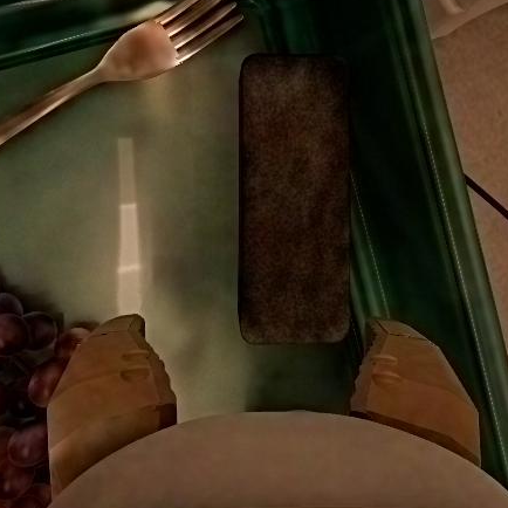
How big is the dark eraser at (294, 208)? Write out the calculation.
Real span ≈ 12.5 cm
Edges: (294, 54), (294, 344)
Apparent span = 344 − 54 = 290 px
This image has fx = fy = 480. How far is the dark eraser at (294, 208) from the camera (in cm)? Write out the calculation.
Distance from the camera = focal length × real span / apparent span = 480 × 12.5 / 290 = 20.7 cm
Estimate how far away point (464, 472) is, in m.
0.072
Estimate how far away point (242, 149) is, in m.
0.203
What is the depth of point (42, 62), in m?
0.227
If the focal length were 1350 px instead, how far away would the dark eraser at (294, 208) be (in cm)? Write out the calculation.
Distance from the camera = focal length × real span / apparent span = 1350 × 12.5 / 290 = 58.2 cm
